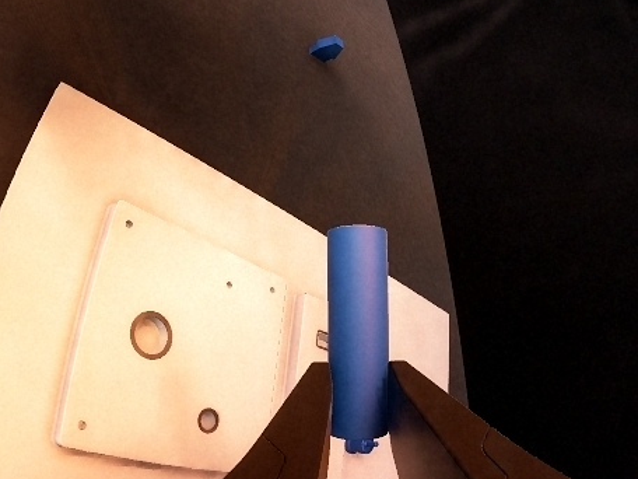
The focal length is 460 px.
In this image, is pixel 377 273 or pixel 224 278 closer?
pixel 377 273

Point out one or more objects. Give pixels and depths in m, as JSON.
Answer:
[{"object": "small blue block", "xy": [326, 51], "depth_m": 0.370}]

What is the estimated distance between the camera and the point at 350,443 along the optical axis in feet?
0.908

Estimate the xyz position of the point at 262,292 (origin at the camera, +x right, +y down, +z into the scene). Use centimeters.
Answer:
(-3.1, 2.8, 24.7)

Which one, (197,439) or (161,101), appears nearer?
(197,439)

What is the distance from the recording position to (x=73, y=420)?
15.2 cm

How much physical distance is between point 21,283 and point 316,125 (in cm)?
25.2

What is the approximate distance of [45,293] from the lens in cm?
16.6

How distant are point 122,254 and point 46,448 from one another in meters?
0.090

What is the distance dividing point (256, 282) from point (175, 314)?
5.5 cm

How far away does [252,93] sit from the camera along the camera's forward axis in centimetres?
30.7

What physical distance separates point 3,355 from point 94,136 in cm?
11.0

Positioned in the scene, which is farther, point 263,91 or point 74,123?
point 263,91

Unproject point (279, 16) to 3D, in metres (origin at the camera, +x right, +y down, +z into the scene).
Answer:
(-0.032, -0.189, 0.357)

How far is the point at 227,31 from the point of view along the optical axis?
0.994ft

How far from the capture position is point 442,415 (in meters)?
0.077

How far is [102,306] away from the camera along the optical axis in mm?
176

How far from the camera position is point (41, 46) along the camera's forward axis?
19.2cm
